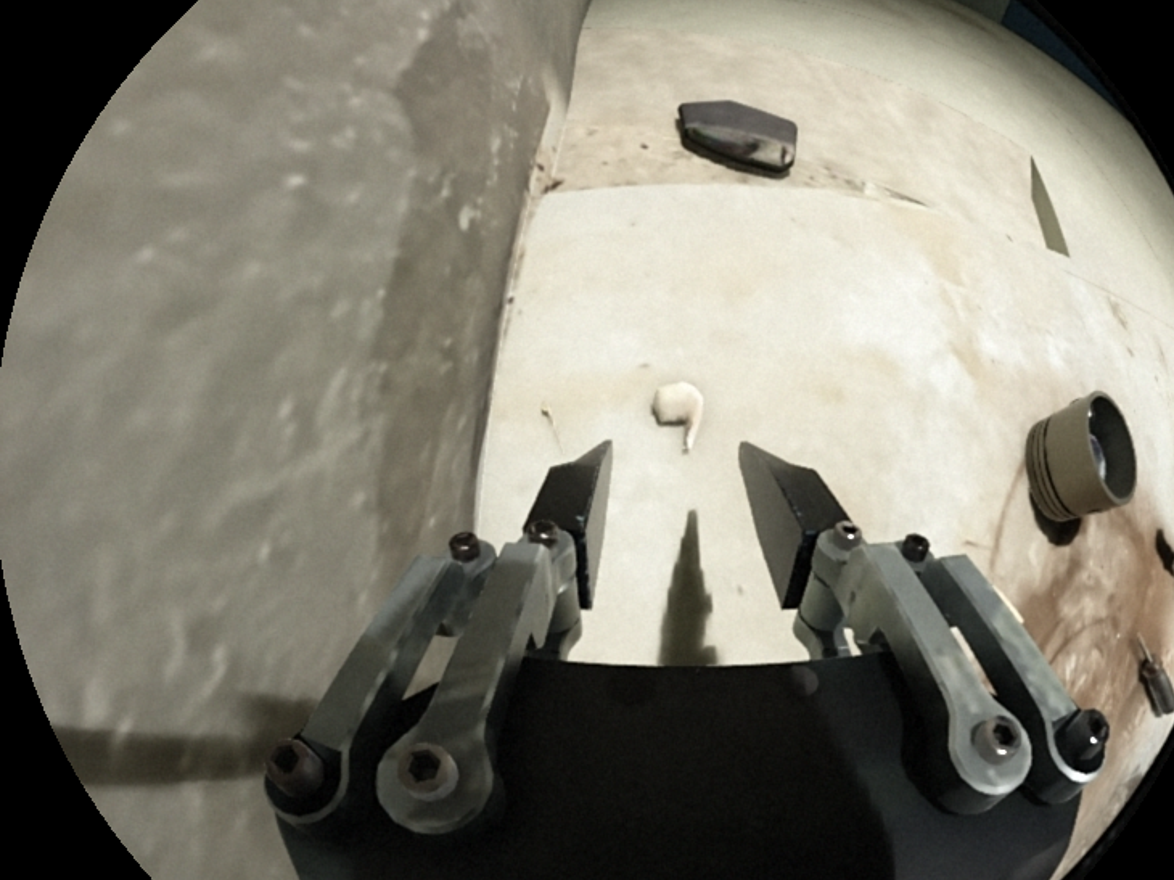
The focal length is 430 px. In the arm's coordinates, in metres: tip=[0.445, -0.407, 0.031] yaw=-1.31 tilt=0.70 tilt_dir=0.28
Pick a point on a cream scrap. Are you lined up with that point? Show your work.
Cream scrap: at (668, 402)
Going straight down, the gripper lands at: (670, 481)
Error right in the image ≈ -0.001 m
Error up in the image ≈ 0.032 m
Image right, in the arm's axes = (cos(yaw), sin(yaw)) = (cos(-1.31), sin(-1.31)) = (0.258, -0.966)
Image up, in the arm's axes = (-sin(yaw), cos(yaw)) = (0.966, 0.258)
Move = error right × image right + error up × image up = -0.001 × (0.258, -0.966) + 0.032 × (0.966, 0.258) = (0.031, 0.009) m
Target = tip + move = (0.445, -0.407) + (0.031, 0.009) = (0.476, -0.398) m
Length of the move = √(0.031² + 0.009²) = 0.032 m
Lined up (within 0.02 m)? 0.032 ≥ 0.02, so no
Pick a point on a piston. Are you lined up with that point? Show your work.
Piston: at (1055, 483)
Going straight down, the gripper lands at: (670, 481)
Error right in the image ≈ 0.206 m
Error up in the image ≈ -0.006 m
Image right, in the arm's axes = (cos(yaw), sin(yaw)) = (cos(-1.31), sin(-1.31)) = (0.258, -0.966)
Image up, in the arm's axes = (-sin(yaw), cos(yaw)) = (0.966, 0.258)
Move = error right × image right + error up × image up = 0.206 × (0.258, -0.966) + (-0.006) × (0.966, 0.258) = (0.047, -0.201) m
Target = tip + move = (0.445, -0.407) + (0.047, -0.201) = (0.492, -0.608) m
Length of the move = √(0.047² + (-0.201)²) = 0.206 m
Lined up (within 0.02 m)? 0.206 ≥ 0.02, so no
